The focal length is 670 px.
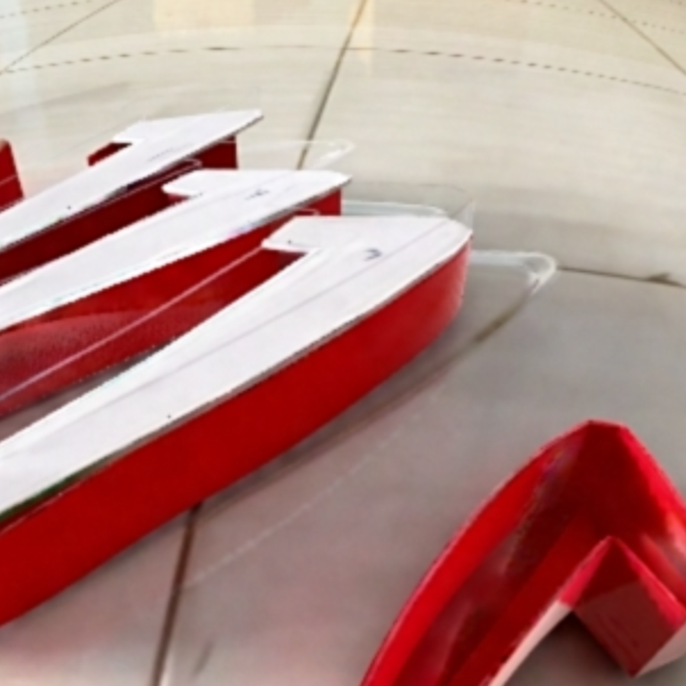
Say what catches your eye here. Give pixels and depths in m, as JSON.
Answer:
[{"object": "white faced red block", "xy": [260, 421], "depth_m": 0.220}]

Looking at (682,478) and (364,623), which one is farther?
(682,478)

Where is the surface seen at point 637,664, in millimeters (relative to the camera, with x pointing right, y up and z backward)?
(86, -92, -165)

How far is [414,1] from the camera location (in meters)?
0.863

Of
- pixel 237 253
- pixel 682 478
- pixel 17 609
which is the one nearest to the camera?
pixel 17 609

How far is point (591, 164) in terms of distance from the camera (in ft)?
1.457

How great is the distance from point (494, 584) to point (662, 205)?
1.038 feet

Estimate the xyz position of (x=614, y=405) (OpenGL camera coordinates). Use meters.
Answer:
(0.112, -0.023, -0.260)

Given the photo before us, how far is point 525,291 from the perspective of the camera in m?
0.318

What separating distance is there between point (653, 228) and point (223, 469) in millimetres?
302

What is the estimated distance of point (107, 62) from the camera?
0.646 metres

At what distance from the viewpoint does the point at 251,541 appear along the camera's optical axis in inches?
8.29

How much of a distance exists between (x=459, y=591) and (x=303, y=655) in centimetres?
5.2

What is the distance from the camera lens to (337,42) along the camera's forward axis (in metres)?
0.666

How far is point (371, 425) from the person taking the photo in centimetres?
25.0

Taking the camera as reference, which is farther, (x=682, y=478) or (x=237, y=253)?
(x=237, y=253)

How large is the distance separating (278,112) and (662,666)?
454mm

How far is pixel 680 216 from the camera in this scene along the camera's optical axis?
1.295 ft
